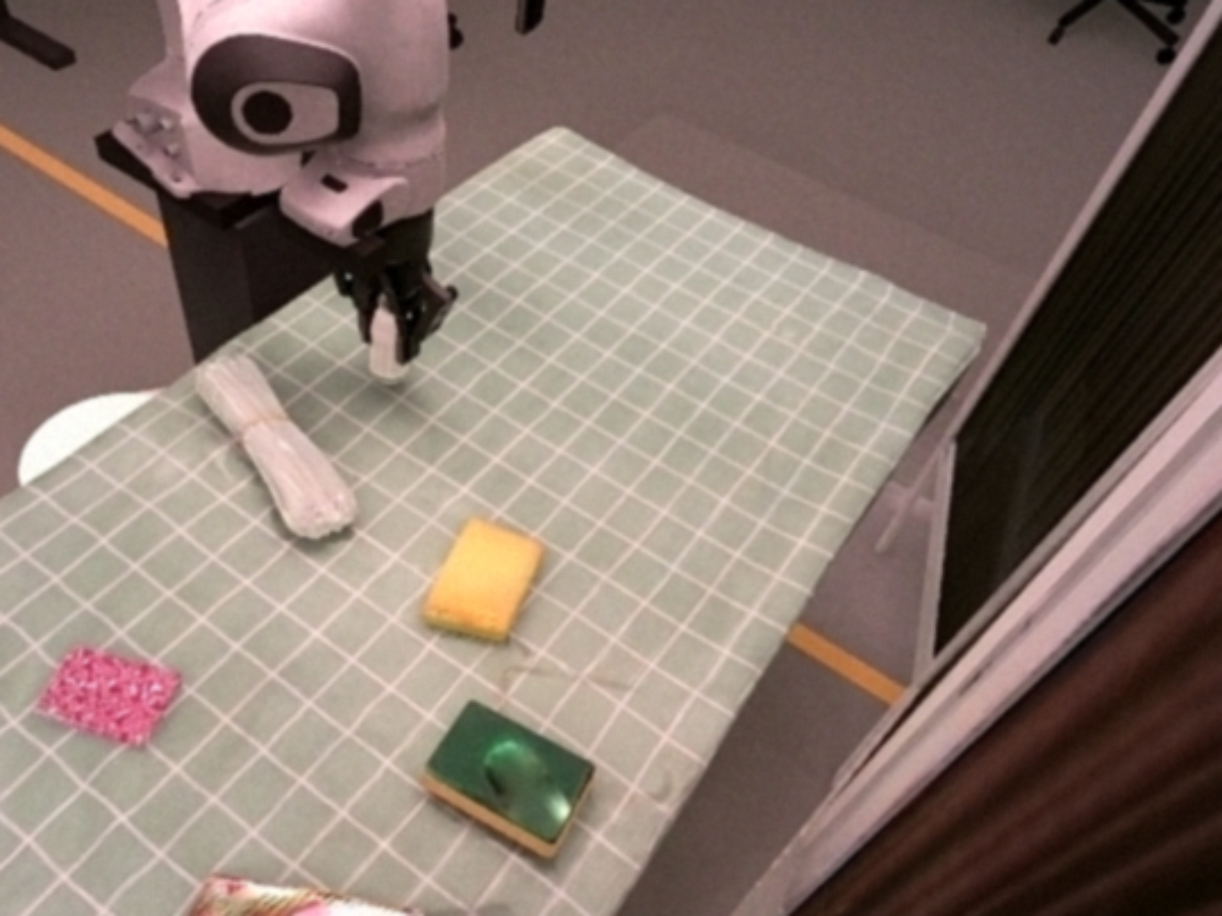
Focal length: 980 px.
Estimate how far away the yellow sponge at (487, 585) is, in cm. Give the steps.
Real size ~ 7.0 cm
Edges: (443, 565), (522, 601)
Size in pixels = sqrt((522 - 443)**2 + (601 - 565)**2) = 87 px
Distance from the camera = focal length * real size / size in pixels = 980 * 7.0 / 87 = 78.9 cm
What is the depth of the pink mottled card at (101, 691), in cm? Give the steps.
Real size ~ 8.6 cm
Edges: (52, 677), (160, 709)
Size in pixels = sqrt((160 - 52)**2 + (709 - 677)**2) = 113 px
Distance from the camera = focal length * real size / size in pixels = 980 * 8.6 / 113 = 74.6 cm
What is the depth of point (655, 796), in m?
0.70
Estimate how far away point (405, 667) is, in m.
0.76
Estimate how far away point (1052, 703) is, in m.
0.47
